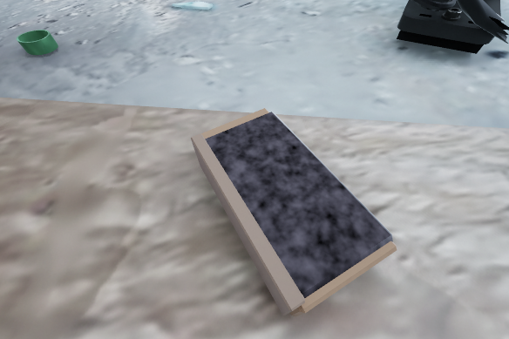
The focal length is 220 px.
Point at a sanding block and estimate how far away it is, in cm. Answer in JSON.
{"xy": [293, 245], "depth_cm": 6.5}
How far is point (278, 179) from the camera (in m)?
0.078
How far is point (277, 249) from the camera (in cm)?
6.5
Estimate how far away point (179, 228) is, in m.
0.093
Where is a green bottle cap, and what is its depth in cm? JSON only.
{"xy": [34, 38], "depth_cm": 23.5}
